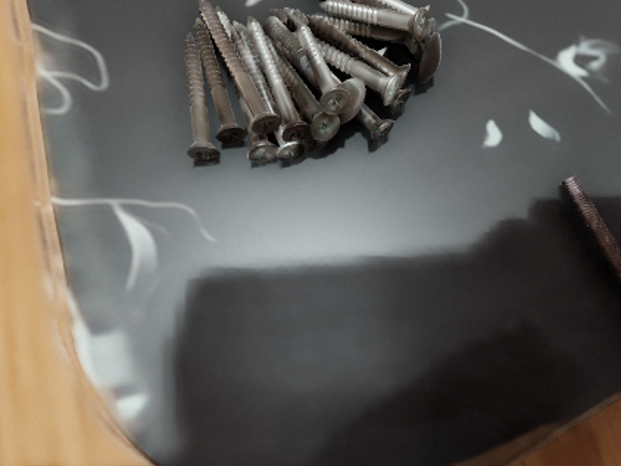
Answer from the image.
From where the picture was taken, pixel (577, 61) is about 138 millimeters away.
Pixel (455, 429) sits 101 millimeters from the camera.
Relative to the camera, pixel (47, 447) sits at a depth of 120 millimeters.
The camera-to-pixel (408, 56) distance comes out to 130 millimeters.
